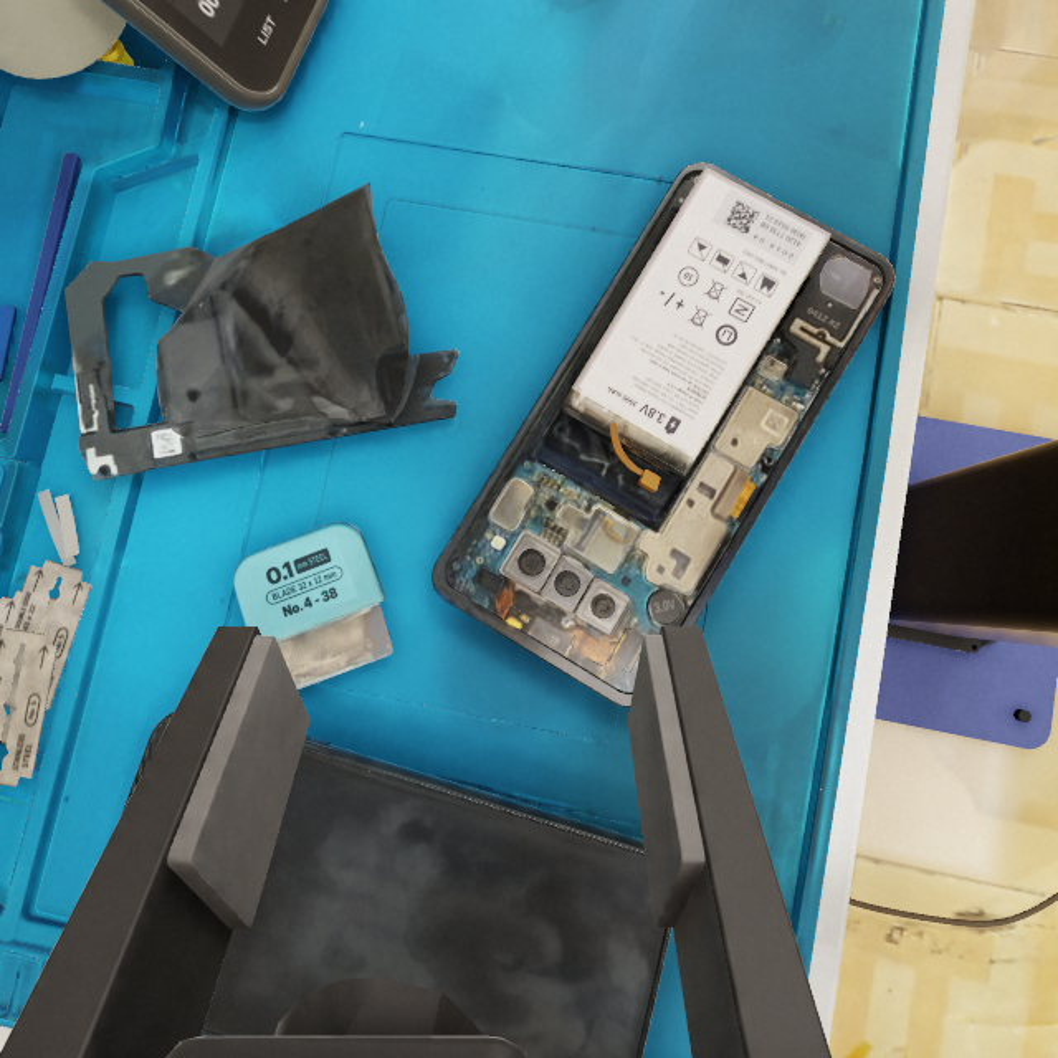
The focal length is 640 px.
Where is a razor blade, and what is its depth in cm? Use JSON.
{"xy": [42, 655], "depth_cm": 18.3}
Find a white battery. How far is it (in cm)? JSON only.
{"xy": [681, 309], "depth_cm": 18.1}
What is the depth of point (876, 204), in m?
0.194
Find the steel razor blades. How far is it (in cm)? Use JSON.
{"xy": [63, 627], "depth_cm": 18.5}
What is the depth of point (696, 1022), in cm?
8.5
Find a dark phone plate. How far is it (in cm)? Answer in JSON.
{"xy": [227, 372], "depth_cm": 18.8}
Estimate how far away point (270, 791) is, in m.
0.105
